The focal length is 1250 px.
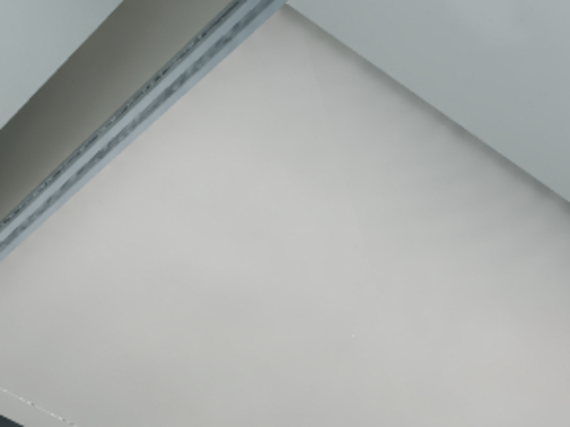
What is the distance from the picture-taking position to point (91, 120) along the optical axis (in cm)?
160.5

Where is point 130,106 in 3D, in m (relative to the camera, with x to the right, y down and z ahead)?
(-0.169, -0.116, 1.364)

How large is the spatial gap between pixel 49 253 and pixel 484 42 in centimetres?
66.5

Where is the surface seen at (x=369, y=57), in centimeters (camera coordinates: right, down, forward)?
(8.6, -15.9, 128.3)

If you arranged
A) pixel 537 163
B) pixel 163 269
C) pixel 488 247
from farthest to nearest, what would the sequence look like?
1. pixel 163 269
2. pixel 488 247
3. pixel 537 163

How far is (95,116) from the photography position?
1.599m

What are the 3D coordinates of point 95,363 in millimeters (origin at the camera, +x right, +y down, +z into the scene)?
(-275, 217, 1808)

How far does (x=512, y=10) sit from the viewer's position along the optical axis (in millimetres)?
1216

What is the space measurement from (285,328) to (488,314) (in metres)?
0.272

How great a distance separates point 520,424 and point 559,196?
0.482 meters

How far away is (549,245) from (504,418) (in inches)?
15.13

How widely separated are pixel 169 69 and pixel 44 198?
0.903 ft

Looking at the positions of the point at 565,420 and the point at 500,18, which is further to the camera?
the point at 565,420

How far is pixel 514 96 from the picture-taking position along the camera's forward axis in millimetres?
1300

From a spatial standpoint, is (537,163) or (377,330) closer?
(537,163)

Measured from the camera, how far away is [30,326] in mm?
1756

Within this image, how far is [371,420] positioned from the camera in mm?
1829

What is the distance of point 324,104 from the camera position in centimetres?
136.0

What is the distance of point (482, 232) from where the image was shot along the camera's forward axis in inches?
58.45

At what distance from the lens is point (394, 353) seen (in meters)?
1.695

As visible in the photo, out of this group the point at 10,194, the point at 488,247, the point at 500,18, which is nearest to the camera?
the point at 500,18

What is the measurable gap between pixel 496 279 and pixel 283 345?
0.326 meters

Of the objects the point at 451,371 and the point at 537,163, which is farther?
the point at 451,371
